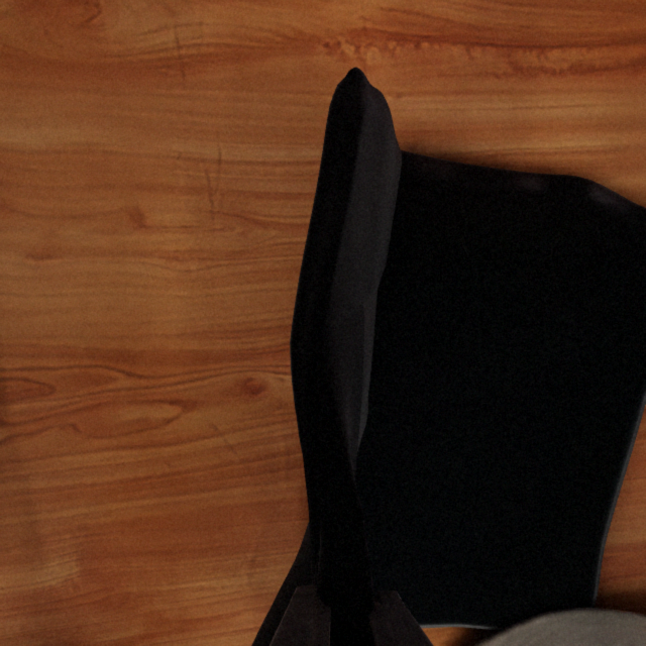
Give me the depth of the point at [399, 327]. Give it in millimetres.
252mm
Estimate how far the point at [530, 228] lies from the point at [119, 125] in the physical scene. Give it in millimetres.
171mm
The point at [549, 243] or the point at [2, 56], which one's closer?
the point at [2, 56]
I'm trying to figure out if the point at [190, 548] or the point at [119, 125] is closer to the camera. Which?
the point at [119, 125]
